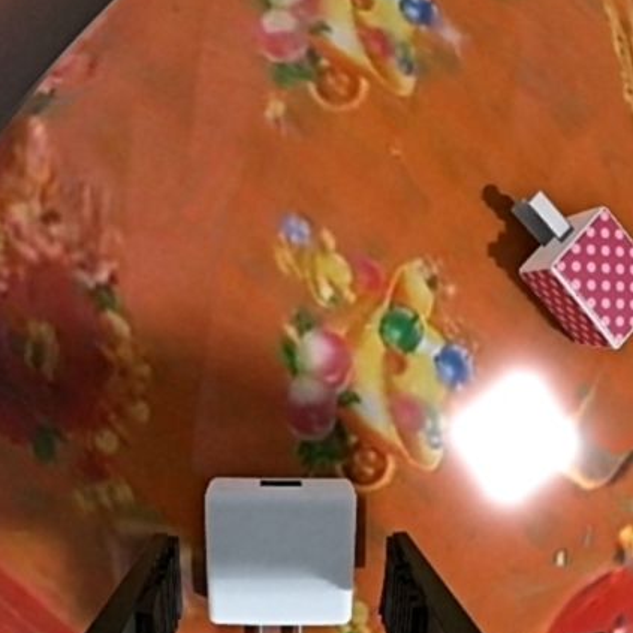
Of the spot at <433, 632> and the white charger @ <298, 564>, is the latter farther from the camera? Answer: yep
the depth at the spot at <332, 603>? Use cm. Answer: 16.6 cm
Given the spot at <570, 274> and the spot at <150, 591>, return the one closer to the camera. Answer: the spot at <150, 591>
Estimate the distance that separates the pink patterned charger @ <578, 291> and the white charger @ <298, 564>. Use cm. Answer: 11.3 cm
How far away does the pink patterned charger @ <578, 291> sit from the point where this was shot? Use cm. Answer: 16.0 cm
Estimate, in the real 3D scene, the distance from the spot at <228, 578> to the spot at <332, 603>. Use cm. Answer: 3.3 cm
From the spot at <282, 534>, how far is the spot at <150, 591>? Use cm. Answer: 5.1 cm
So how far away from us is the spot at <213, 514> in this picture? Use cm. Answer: 16.4 cm
